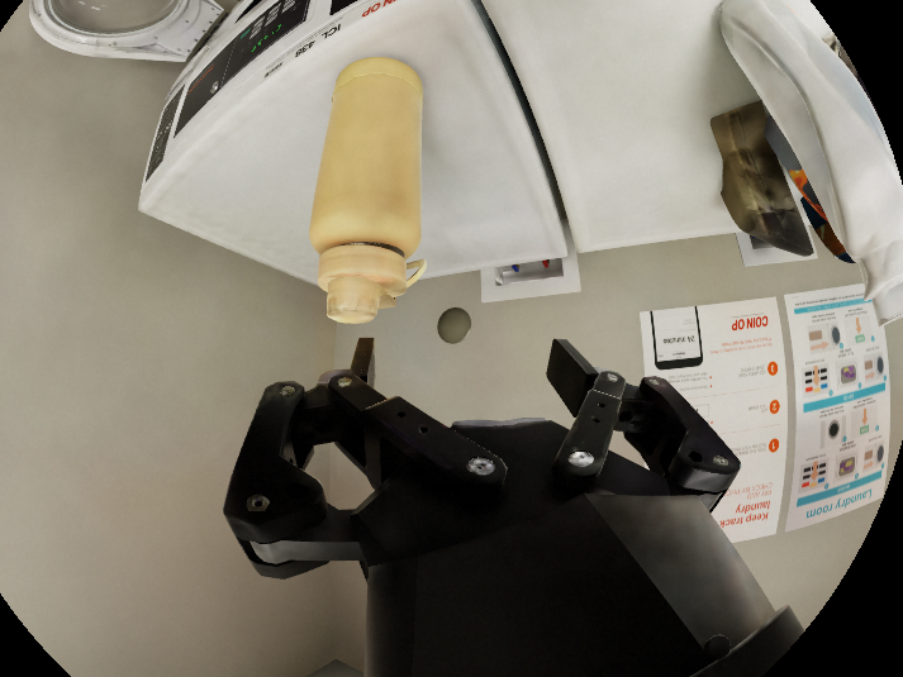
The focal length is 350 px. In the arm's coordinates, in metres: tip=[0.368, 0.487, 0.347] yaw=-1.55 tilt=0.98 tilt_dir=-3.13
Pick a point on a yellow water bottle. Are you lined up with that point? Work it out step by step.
Yellow water bottle: at (379, 98)
Spot straight below the gripper: (450, 29)
Gap right in the image ≈ -0.061 m
Gap up in the image ≈ -0.039 m
Image right, in the arm's axes = (cos(yaw), sin(yaw)) = (cos(-1.55), sin(-1.55)) = (0.021, -1.000)
Image up, in the arm's axes = (-sin(yaw), cos(yaw)) = (1.000, 0.021)
Move = gap right × image right + gap up × image up = -0.061 × (0.021, -1.000) + (-0.039) × (1.000, 0.021) = (-0.040, 0.060) m
New position = tip + move = (0.368, 0.487) + (-0.040, 0.060) = (0.328, 0.547) m
Length of the move = √((-0.040)² + 0.060²) = 0.072 m
Lined up (within 0.02 m)? 0.072 ≥ 0.02, so no
